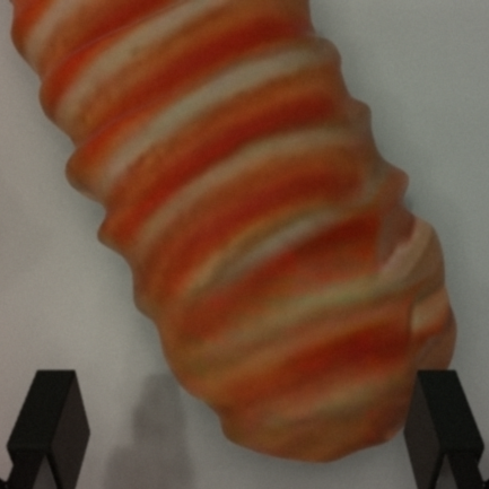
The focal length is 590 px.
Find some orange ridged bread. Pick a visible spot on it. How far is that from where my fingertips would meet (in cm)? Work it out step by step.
Where the fingertips would meet: at (247, 402), depth ≈ 10.8 cm
Orange ridged bread: at (328, 340), depth ≈ 11.3 cm
Forward = object depth − fingertip depth = 11.3 − 10.8 = 0.5 cm
Right of the fingertips ≈ 1.5 cm
Down from the fingertips ≈ -1.1 cm
Distance = √(forward² + right² + down²) = √(0.5² + 1.5² + (-1.1)²) = 1.9 cm
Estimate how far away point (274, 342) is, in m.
0.111
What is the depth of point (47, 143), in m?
0.155
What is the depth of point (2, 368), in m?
0.144
